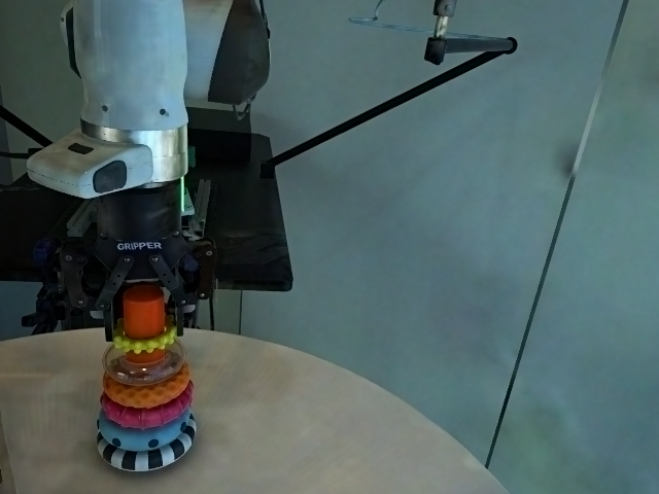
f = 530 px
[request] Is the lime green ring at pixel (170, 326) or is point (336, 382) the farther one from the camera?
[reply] Point (336, 382)
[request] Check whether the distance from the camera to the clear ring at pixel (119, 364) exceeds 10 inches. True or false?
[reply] True
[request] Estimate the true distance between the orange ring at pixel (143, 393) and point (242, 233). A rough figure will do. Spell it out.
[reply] Twenty-five inches
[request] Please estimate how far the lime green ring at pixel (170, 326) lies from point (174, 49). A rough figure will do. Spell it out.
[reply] Eleven inches
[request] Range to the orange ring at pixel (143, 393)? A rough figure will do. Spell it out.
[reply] Twenty-one inches
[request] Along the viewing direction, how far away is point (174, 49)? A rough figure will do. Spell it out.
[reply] Seventeen inches
